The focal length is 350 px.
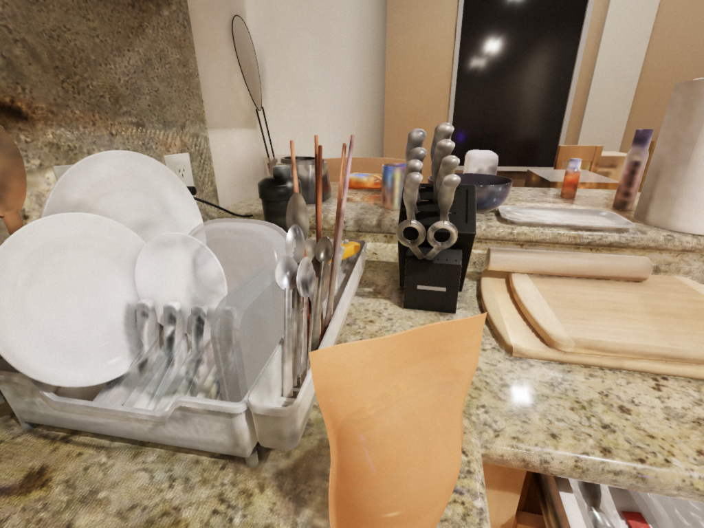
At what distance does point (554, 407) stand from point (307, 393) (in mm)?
306

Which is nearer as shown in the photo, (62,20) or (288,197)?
(62,20)

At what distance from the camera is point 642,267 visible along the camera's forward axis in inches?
25.50

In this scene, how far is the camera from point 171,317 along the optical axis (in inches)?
16.92

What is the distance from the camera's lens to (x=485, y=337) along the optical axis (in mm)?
563

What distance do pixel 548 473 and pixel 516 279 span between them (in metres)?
0.38

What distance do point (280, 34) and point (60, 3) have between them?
846 millimetres

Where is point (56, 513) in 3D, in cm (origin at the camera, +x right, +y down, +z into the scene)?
(-26.8, 22.7, 31.4)

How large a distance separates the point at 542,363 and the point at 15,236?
2.113 ft

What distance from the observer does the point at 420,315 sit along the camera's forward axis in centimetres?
62.6

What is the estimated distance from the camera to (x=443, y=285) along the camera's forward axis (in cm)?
61.1

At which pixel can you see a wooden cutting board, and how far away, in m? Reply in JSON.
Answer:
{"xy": [512, 323], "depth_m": 0.570}

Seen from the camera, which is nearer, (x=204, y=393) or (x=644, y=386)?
(x=204, y=393)

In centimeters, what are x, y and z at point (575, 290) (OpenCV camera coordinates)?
(41.3, 4.9, 63.9)

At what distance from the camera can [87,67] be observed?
1.769 ft

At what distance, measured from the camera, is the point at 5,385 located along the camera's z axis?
367 millimetres

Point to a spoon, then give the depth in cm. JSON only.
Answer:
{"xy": [322, 244], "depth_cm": 41.8}

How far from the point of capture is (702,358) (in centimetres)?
46.5

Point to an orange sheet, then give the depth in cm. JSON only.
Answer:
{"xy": [390, 393], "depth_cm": 23.8}

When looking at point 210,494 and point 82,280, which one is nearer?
point 210,494
